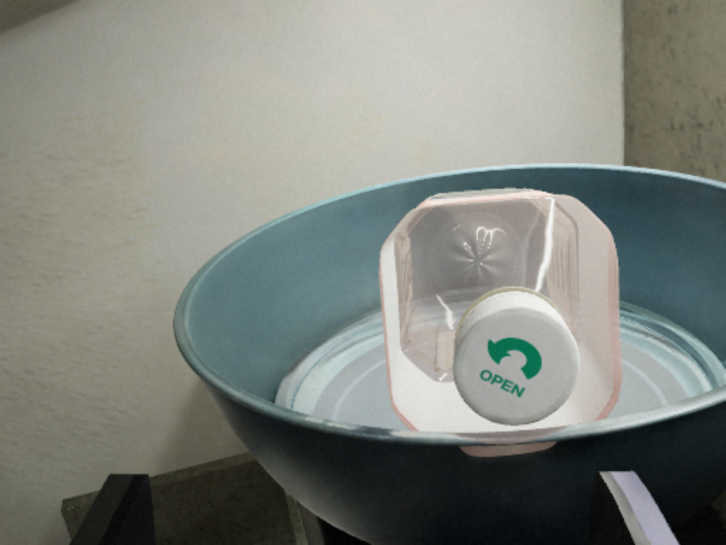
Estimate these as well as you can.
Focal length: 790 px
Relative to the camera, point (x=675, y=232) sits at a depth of 44.8 centimetres.
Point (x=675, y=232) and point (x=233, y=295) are 25.1 centimetres apart.
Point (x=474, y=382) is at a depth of 19.5 centimetres.
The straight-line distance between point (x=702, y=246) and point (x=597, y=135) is 34.4 centimetres.
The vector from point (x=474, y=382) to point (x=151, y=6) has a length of 52.1 centimetres.
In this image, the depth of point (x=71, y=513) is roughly 74.3 centimetres.
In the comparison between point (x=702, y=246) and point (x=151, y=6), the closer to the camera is point (x=702, y=246).
